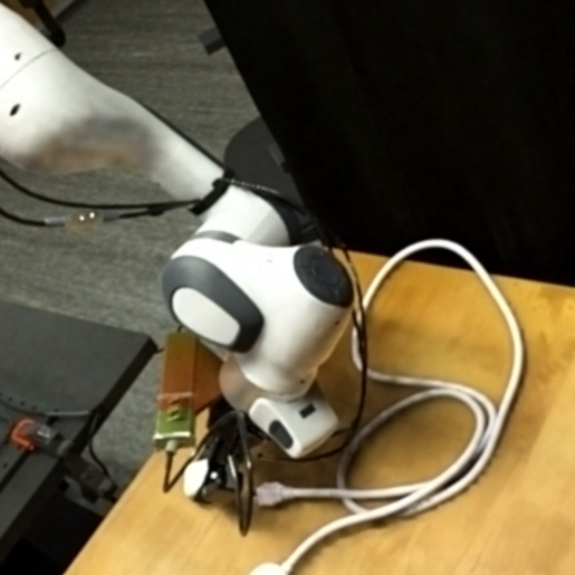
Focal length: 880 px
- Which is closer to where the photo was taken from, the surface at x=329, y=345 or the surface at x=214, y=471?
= surface at x=329, y=345
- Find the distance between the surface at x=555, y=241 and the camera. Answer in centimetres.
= 102.6
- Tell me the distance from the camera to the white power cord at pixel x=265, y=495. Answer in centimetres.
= 97.4
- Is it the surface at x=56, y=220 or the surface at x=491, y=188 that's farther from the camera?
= surface at x=491, y=188
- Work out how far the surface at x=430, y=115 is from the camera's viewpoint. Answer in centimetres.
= 104.9
